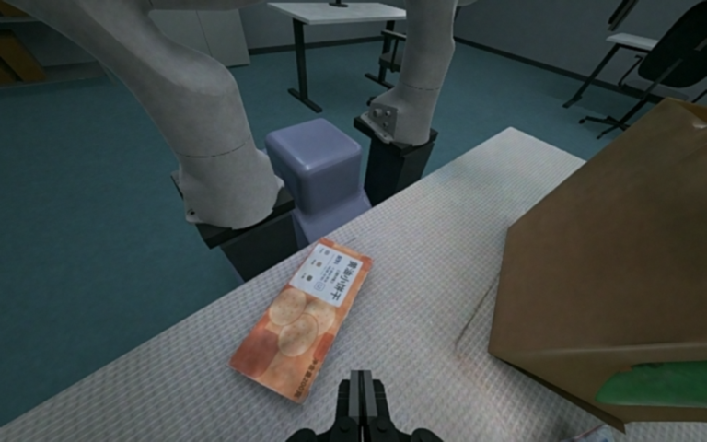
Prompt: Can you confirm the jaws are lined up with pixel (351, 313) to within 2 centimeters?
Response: no

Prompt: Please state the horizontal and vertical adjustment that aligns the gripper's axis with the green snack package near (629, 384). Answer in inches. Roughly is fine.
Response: 12 inches to the right; 3 inches down

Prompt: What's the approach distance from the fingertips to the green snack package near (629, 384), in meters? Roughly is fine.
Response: 0.11 meters

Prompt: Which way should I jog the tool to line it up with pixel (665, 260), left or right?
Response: right

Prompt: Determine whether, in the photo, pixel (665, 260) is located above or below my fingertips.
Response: above

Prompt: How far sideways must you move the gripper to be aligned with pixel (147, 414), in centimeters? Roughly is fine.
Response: 24 centimeters to the left

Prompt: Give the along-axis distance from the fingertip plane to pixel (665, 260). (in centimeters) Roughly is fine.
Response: 5 centimeters

